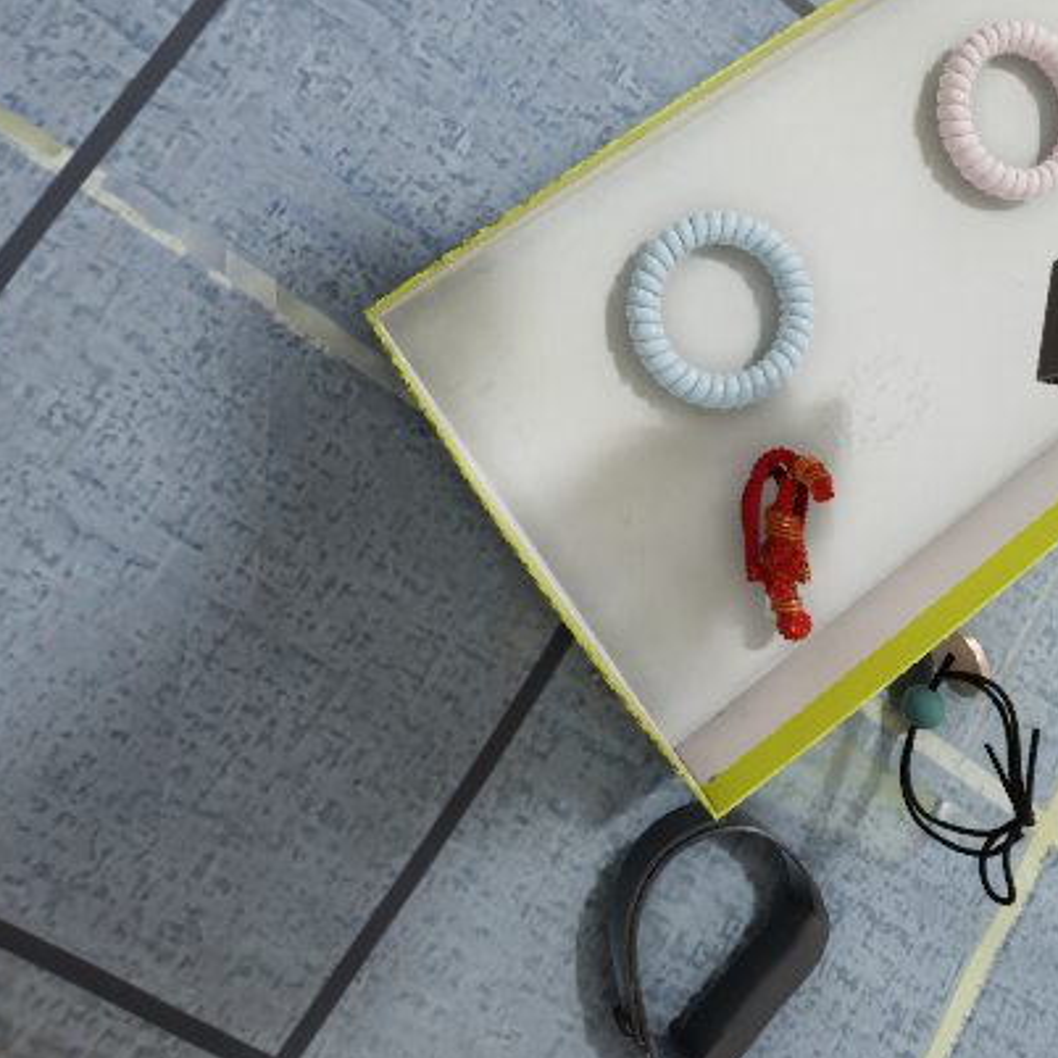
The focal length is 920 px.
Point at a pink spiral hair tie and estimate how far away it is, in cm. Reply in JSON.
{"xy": [951, 85], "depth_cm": 27.8}
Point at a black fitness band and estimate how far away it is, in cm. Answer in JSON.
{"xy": [748, 1011], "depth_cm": 25.3}
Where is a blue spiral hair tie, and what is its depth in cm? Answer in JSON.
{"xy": [764, 246], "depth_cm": 26.1}
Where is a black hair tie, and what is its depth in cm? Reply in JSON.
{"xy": [967, 669], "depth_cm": 27.0}
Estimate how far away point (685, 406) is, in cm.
26.6
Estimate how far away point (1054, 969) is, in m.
0.299
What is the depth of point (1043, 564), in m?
0.299
